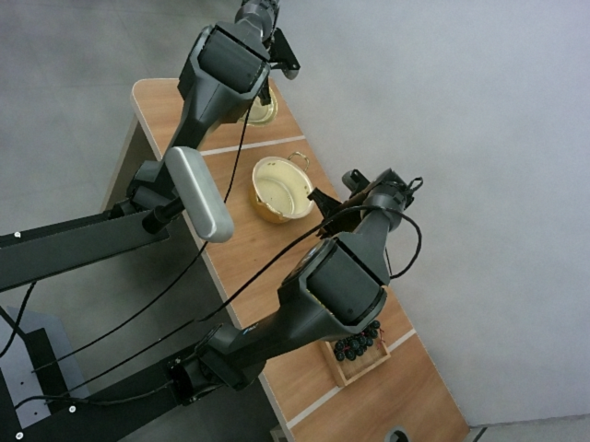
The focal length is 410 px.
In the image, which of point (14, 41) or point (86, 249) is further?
point (14, 41)

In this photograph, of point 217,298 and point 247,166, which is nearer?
point 247,166

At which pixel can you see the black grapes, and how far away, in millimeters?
(344,349), 887 millimeters

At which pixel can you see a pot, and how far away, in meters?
(272, 192), 1.031 meters

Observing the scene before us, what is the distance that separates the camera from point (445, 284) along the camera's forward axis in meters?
0.976

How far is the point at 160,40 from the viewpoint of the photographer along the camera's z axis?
2.119 meters

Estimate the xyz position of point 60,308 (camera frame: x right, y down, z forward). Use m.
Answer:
(-0.757, 0.284, 1.338)

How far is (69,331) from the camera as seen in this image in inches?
52.12

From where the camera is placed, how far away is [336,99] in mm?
1080

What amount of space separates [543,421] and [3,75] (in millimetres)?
2052

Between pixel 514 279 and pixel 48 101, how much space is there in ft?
5.698

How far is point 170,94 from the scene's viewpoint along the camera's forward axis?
3.298ft

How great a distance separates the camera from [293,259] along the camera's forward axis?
974mm

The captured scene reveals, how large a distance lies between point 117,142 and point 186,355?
125.5 centimetres

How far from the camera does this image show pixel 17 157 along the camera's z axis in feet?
4.863

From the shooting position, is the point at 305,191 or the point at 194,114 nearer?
the point at 194,114

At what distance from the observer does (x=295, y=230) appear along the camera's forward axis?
3.335 ft

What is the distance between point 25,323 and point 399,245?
973 millimetres

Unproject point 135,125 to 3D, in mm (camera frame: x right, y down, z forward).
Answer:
(-398, -239, 1038)
